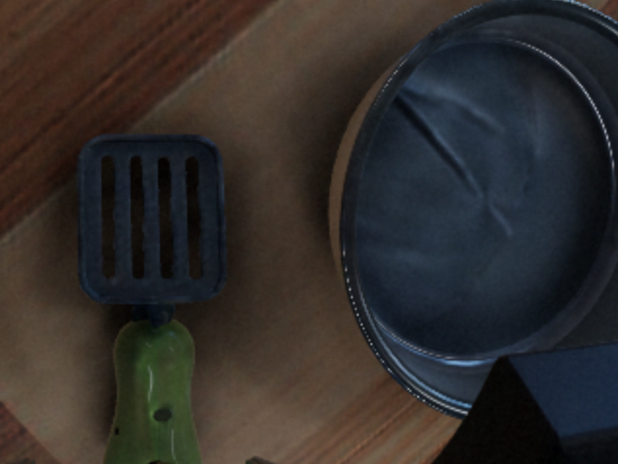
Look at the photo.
(1) Determine whether the point at (283, 412) is positioned farther from the camera than the point at (63, 34). (yes/no)
Solution: Yes
(2) Estimate how far from the lens the point at (145, 16) is. Give it in m. A rough figure will do. Reply in plain English.
Solution: About 0.17 m.
(3) Estimate the distance that separates the point at (277, 386) and the silver pot seen at (533, 213). Give it in m. A rough figure will do. Reply in plain English.
Solution: Best guess: 0.08 m.
